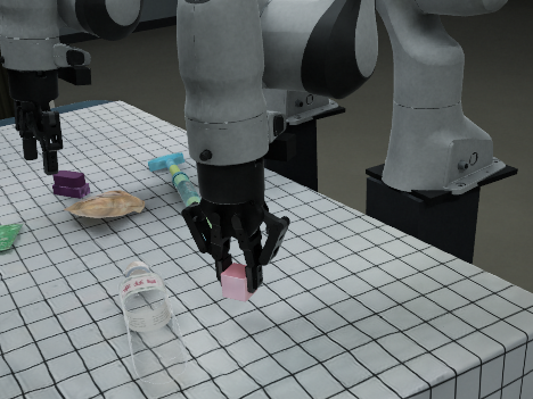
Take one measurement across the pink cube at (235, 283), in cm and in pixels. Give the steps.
Actual size ≈ 4.6 cm
Opposite edges: (228, 267), (243, 301)
Apparent size = sqrt((243 - 228)^2 + (301 - 267)^2) = 37 px
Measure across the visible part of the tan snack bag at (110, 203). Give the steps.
Actual size ≈ 12.9 cm
Opposite edges: (64, 209), (141, 200)
Apparent size = sqrt((141 - 64)^2 + (209 - 200)^2) = 78 px
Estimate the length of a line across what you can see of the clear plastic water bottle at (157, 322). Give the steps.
Actual size ≈ 5.5 cm
Opposite edges: (127, 329), (176, 319)
Apparent size = sqrt((176 - 127)^2 + (329 - 319)^2) = 50 px
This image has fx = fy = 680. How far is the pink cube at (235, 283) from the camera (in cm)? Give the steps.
Depth = focal length * actual size / apparent size = 680 * 4.6 / 37 = 84.5 cm
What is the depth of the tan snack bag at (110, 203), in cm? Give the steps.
Depth = focal length * actual size / apparent size = 680 * 12.9 / 78 = 112.5 cm
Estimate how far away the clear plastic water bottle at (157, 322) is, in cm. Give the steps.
Depth = focal length * actual size / apparent size = 680 * 5.5 / 50 = 74.8 cm
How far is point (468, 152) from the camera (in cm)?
115.9
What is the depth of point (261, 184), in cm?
75.6
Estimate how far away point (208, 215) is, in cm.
79.6
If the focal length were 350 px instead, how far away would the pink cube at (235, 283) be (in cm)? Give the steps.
Depth = focal length * actual size / apparent size = 350 * 4.6 / 37 = 43.5 cm
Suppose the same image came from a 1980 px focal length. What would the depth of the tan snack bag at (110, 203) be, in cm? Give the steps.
Depth = focal length * actual size / apparent size = 1980 * 12.9 / 78 = 327.5 cm
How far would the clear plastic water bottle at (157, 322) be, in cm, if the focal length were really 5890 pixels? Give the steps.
Depth = focal length * actual size / apparent size = 5890 * 5.5 / 50 = 647.9 cm
